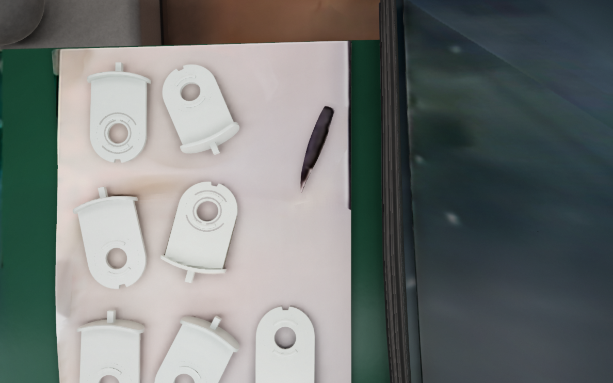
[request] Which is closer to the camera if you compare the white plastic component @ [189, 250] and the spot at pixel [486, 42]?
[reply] spot at pixel [486, 42]
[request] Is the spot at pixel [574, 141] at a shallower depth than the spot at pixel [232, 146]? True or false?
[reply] true
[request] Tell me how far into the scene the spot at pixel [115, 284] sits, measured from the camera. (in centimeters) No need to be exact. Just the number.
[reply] 48
